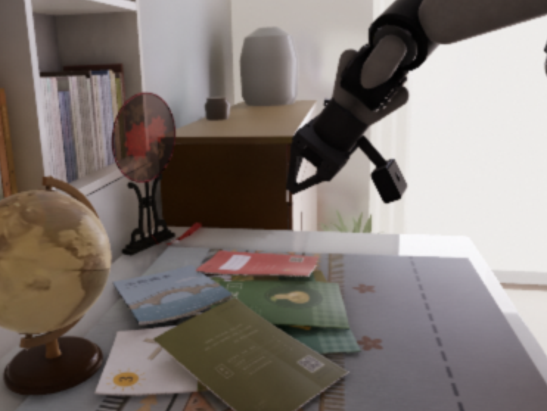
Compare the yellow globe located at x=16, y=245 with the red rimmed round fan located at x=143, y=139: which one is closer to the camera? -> The yellow globe.
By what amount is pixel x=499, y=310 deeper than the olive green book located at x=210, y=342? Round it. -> 17 cm.
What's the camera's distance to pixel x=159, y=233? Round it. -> 130 cm.
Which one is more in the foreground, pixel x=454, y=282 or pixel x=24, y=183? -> Pixel x=24, y=183.
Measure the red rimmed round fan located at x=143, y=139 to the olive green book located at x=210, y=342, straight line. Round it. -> 59 cm.
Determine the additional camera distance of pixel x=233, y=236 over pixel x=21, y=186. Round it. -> 42 cm.
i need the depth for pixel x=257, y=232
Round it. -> 136 cm.
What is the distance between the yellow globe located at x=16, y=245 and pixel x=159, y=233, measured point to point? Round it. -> 67 cm.
